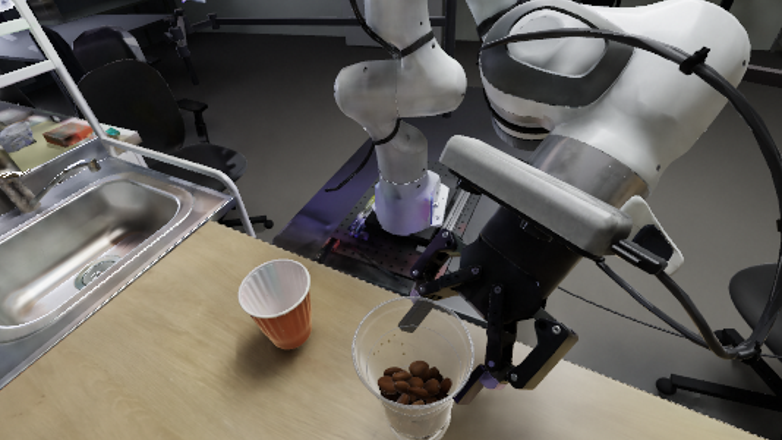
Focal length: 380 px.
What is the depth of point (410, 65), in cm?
67.4
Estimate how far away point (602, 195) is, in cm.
27.3
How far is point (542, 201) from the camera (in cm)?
23.1
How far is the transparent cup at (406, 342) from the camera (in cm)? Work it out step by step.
Actual size ≈ 11.9 cm
Endpoints: (383, 302), (451, 417)
Size in pixels = sqrt((451 - 383)^2 + (417 - 302)^2) = 134 px
Distance = focal length * actual size / size in pixels = 380 * 11.9 / 134 = 33.7 cm
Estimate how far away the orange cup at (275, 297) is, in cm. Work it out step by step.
Actual size ≈ 12.0 cm
Endpoints: (275, 259), (275, 344)
Size in pixels = 344 - 259 = 85 px
Distance = focal length * actual size / size in pixels = 380 * 12.0 / 85 = 53.6 cm
